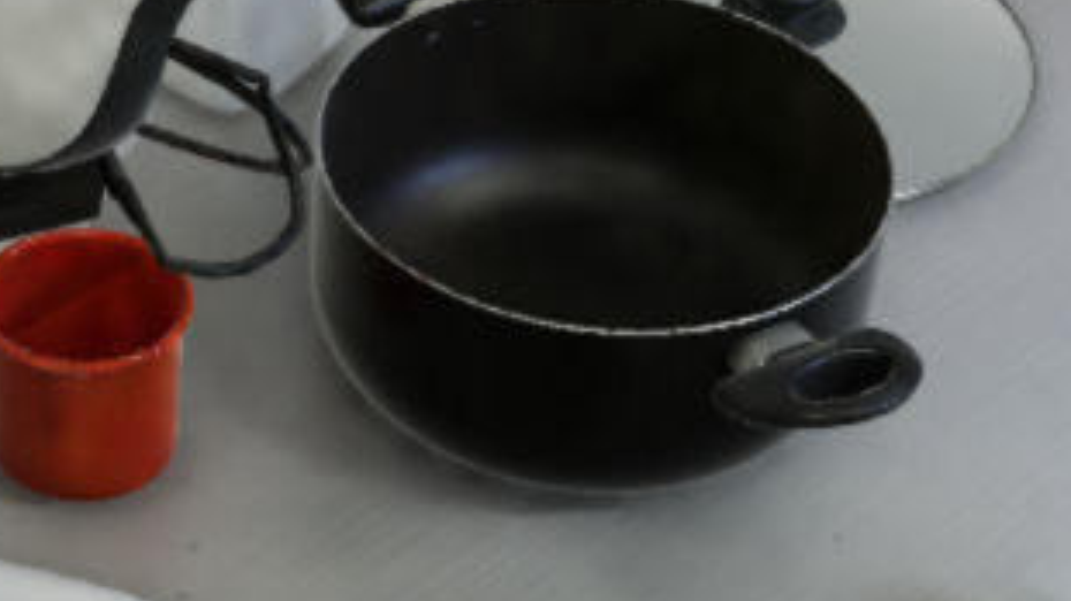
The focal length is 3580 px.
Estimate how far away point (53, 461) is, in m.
1.466
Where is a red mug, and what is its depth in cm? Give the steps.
Location: (50, 378)
Edges: (82, 227), (82, 500)
Apparent span = 500 - 227 = 273 px
Physical span ~ 11.4 cm
Distance = focal length * physical span / apparent span = 3580 * 11.4 / 273 = 149.5 cm
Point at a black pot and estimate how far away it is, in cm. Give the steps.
Location: (651, 215)
Edges: (311, 222), (887, 222)
Apparent span = 887 - 311 = 576 px
Physical span ~ 25.4 cm
Distance = focal length * physical span / apparent span = 3580 * 25.4 / 576 = 157.9 cm
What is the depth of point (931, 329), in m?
1.587
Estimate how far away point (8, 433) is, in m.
1.471
